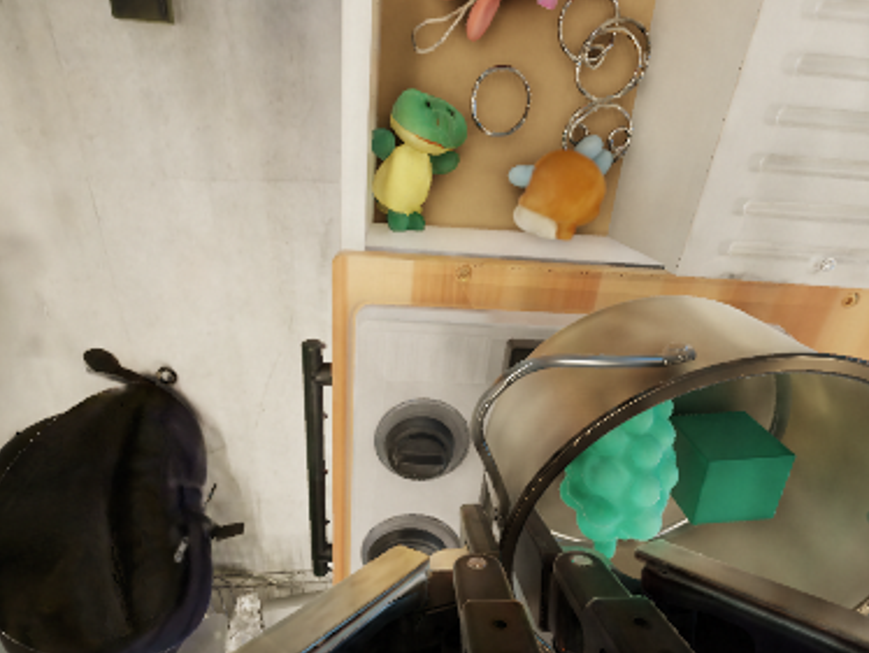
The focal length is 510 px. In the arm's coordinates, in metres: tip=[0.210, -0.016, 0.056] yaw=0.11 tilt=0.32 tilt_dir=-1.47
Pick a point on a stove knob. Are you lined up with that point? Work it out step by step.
Stove knob: pixel (431, 458)
Going straight down, the gripper lands at: (462, 389)
Gap right in the picture ≈ -0.016 m
Gap up in the picture ≈ -0.028 m
Picture right, in the arm's axes = (cos(yaw), sin(yaw)) = (cos(0.11), sin(0.11)) = (0.994, 0.110)
Picture up, in the arm's axes = (-sin(yaw), cos(yaw)) = (-0.110, 0.994)
Move = gap right × picture right + gap up × picture up = -0.016 × (0.994, 0.110) + (-0.028) × (-0.110, 0.994) = (-0.013, -0.030) m
Target = tip + move = (0.210, -0.016) + (-0.013, -0.030) = (0.197, -0.046) m
Length of the move = √((-0.013)² + (-0.030)²) = 0.033 m
Lined up (within 0.02 m)? 0.033 ≥ 0.02, so no
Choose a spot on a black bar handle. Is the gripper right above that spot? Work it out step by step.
Black bar handle: pixel (314, 428)
Going straight down, the gripper lands at: (462, 389)
Gap right in the picture ≈ -0.090 m
Gap up in the picture ≈ -0.066 m
Picture right, in the arm's axes = (cos(yaw), sin(yaw)) = (cos(0.11), sin(0.11)) = (0.994, 0.110)
Picture up, in the arm's axes = (-sin(yaw), cos(yaw)) = (-0.110, 0.994)
Move = gap right × picture right + gap up × picture up = -0.090 × (0.994, 0.110) + (-0.066) × (-0.110, 0.994) = (-0.082, -0.076) m
Target = tip + move = (0.210, -0.016) + (-0.082, -0.076) = (0.128, -0.092) m
Length of the move = √((-0.082)² + (-0.076)²) = 0.112 m
Lined up (within 0.02 m)? 0.112 ≥ 0.02, so no
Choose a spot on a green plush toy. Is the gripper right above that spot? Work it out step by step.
Green plush toy: pixel (398, 182)
Going straight down, the gripper lands at: (462, 389)
Gap right in the picture ≈ -0.029 m
Gap up in the picture ≈ 0.090 m
Picture right, in the arm's axes = (cos(yaw), sin(yaw)) = (cos(0.11), sin(0.11)) = (0.994, 0.110)
Picture up, in the arm's axes = (-sin(yaw), cos(yaw)) = (-0.110, 0.994)
Move = gap right × picture right + gap up × picture up = -0.029 × (0.994, 0.110) + 0.090 × (-0.110, 0.994) = (-0.039, 0.086) m
Target = tip + move = (0.210, -0.016) + (-0.039, 0.086) = (0.171, 0.070) m
Length of the move = √((-0.039)² + 0.086²) = 0.094 m
Lined up (within 0.02 m)? 0.094 ≥ 0.02, so no
